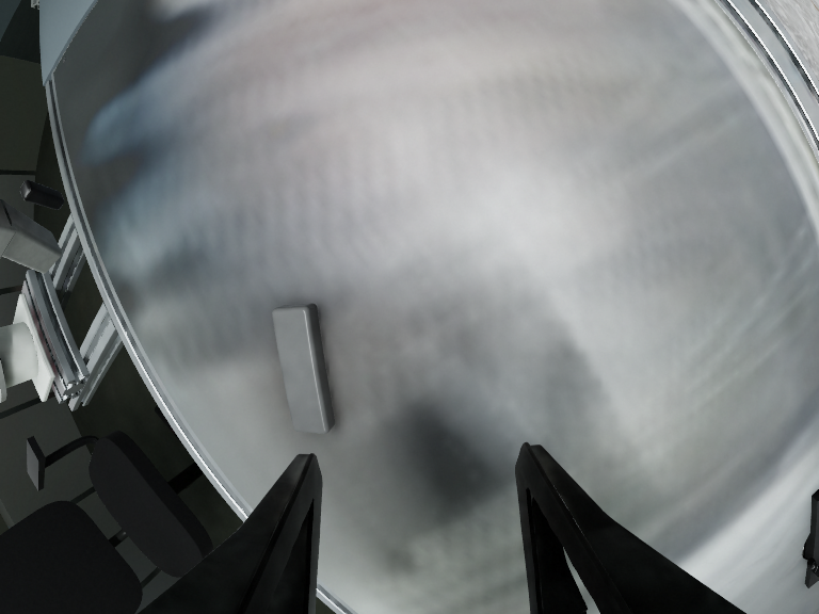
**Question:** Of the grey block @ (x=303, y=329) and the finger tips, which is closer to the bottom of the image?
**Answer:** The finger tips are nearer the bottom of the image than the grey block @ (x=303, y=329).

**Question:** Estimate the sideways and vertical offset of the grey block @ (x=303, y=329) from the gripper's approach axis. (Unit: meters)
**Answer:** It's 0.058 m left and 0.018 m down.

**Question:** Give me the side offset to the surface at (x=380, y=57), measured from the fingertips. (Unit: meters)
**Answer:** 0.017 m left or so.

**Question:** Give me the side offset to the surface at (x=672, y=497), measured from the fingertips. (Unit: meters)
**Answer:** 0.166 m right or so.

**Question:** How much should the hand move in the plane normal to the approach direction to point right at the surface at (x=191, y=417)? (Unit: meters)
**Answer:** The gripper should go 0.169 m left and 0.107 m down.

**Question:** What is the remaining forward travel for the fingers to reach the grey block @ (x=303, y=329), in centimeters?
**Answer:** It's 9.9 cm.

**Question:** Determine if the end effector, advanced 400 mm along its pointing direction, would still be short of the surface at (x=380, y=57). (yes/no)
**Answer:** no

